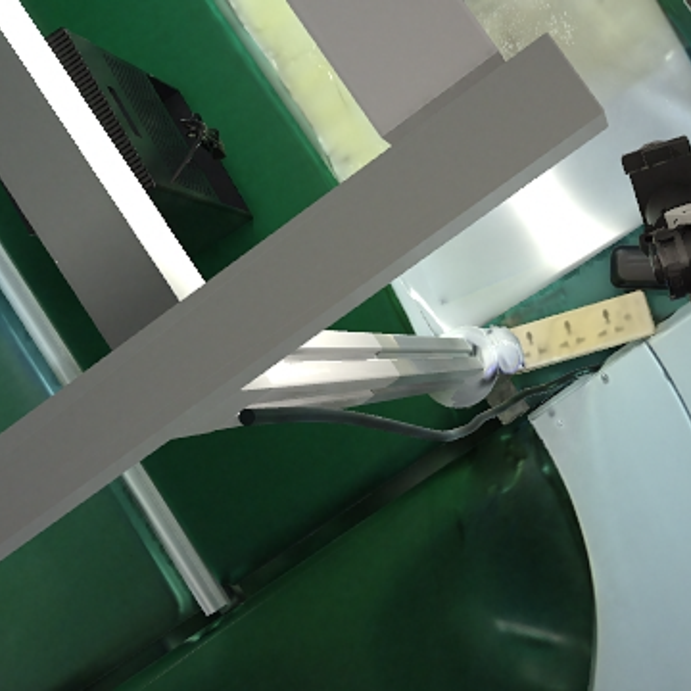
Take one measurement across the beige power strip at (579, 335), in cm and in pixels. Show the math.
Actual span ~ 5.4 cm
Endpoints: (572, 309), (585, 354)
Apparent span = sqrt((585 - 572)**2 + (354 - 309)**2) = 47 px
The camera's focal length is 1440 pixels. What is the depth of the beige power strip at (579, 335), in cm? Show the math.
Distance = focal length * actual span / apparent span = 1440 * 5.4 / 47 = 165.4 cm
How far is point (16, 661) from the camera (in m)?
1.855
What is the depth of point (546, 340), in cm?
164.1
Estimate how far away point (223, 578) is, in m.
1.793
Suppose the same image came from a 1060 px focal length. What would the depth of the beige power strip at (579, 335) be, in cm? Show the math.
Distance = focal length * actual span / apparent span = 1060 * 5.4 / 47 = 121.8 cm
